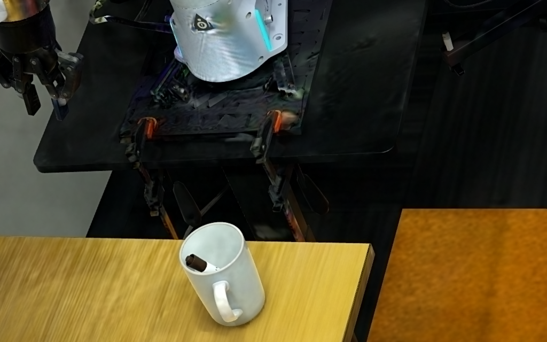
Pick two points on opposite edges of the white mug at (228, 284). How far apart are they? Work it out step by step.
Actual size: about 14.3 cm
Opposite edges: (200, 227), (247, 321)
Apparent size = sqrt((247 - 200)^2 + (321 - 227)^2) = 105 px
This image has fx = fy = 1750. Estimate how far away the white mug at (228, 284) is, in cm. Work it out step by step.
Distance = focal length * actual size / apparent size = 1750 * 14.3 / 105 = 238.3 cm
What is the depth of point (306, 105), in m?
2.661
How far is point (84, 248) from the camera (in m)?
2.554
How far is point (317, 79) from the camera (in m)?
2.708
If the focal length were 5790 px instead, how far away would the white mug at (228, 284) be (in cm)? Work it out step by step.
Distance = focal length * actual size / apparent size = 5790 * 14.3 / 105 = 788.5 cm
